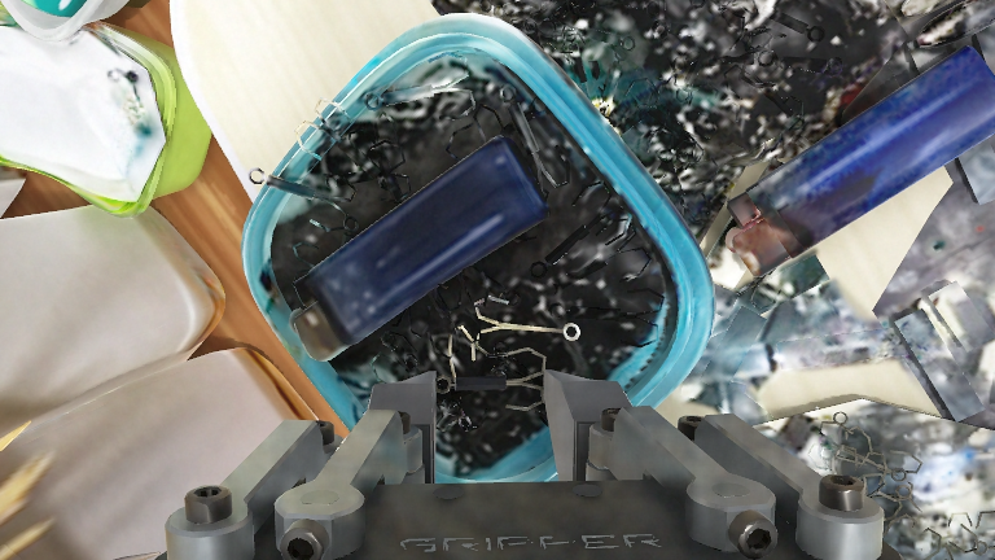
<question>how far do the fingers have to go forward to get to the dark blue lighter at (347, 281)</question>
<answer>approx. 1.8 cm</answer>
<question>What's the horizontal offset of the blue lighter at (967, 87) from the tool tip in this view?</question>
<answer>right 12.6 cm</answer>
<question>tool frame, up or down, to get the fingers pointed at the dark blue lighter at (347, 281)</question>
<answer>up</answer>
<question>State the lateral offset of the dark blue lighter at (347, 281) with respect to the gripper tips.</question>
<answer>left 3.6 cm</answer>
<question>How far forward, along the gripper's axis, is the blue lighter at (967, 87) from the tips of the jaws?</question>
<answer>approx. 2.3 cm</answer>
